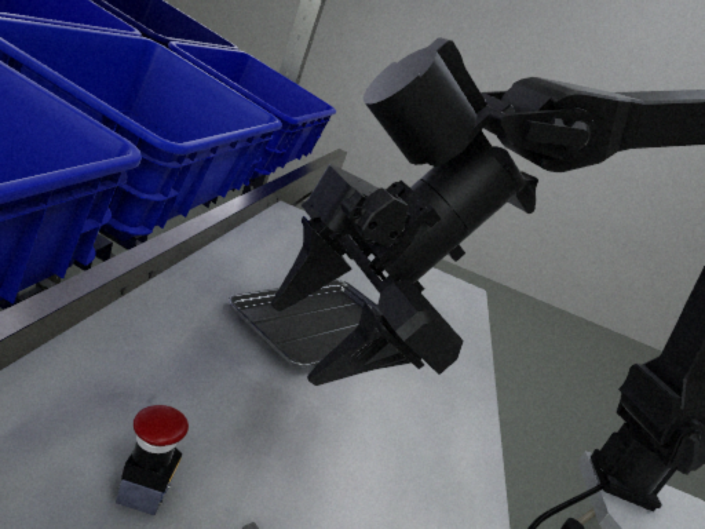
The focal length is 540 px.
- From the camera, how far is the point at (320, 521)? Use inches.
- 17.5in.
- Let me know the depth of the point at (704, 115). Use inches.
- 15.8in.
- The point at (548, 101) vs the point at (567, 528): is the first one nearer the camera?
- Yes.
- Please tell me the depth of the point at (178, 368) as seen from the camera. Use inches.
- 21.5in.
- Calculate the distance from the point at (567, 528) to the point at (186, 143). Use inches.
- 71.6in.
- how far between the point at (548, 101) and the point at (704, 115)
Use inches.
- 5.4in.
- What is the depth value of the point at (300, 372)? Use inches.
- 24.3in.
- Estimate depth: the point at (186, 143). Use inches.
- 25.3in.
